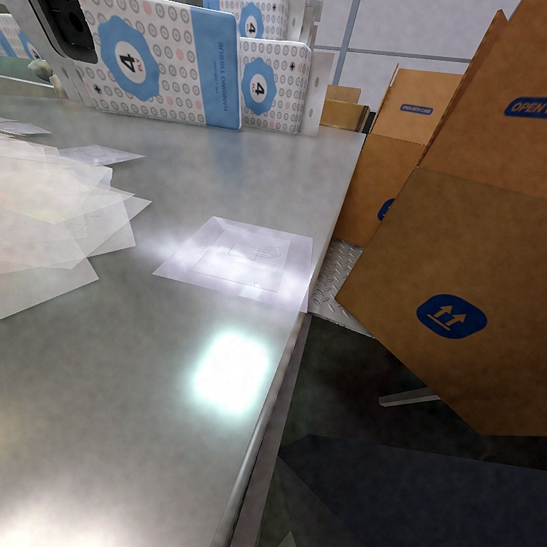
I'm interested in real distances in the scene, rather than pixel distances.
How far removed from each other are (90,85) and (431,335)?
839mm

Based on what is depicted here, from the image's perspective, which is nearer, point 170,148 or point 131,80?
point 170,148

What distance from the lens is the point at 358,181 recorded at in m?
0.540

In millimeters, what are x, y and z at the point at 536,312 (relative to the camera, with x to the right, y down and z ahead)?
(316, 47, 192)

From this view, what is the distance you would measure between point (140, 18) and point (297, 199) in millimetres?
476

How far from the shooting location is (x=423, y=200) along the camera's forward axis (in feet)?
0.791

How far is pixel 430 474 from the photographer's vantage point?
0.172m

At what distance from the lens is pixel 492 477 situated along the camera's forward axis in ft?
0.457

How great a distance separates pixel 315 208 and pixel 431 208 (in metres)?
0.223

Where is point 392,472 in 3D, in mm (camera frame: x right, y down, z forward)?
(149, 250, 202)

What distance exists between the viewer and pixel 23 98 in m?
0.368

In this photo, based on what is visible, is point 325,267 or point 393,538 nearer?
point 393,538

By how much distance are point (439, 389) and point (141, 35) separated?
0.874 metres

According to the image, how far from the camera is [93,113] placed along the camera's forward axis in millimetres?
337

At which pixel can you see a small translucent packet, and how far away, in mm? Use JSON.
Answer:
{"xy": [271, 256], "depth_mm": 79}

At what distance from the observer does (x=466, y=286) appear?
234 mm

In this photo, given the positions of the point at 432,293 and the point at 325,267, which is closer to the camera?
the point at 432,293

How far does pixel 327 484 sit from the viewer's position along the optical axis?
23.7 centimetres
